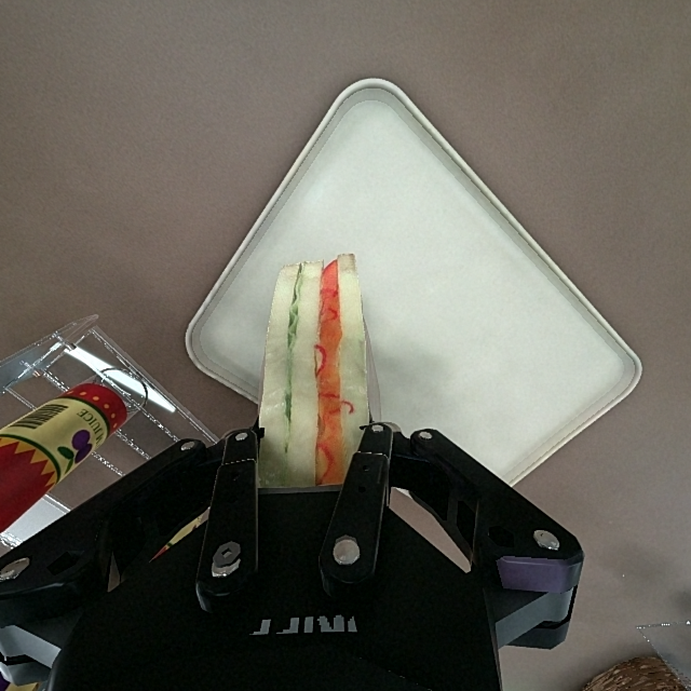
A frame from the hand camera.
Q: What distance is the surface at (546, 229) from the camera at?
A: 23.8 centimeters
Q: How much distance separates the camera from the red bottle at (87, 406)?
A: 20.9 centimeters
Q: Estimate depth: the surface at (25, 443).
A: 16.9 centimeters
Q: What's the range from the camera to the surface at (407, 143)?
A: 20.7 centimeters
Q: which is nearer, the surface at (181, 526) or the surface at (81, 180)
A: the surface at (181, 526)
Q: I'd like the distance from the camera to the surface at (595, 475).
A: 34.5 centimeters
Q: Distance, the surface at (407, 143) to the red bottle at (87, 406)?
A: 30.9 centimeters
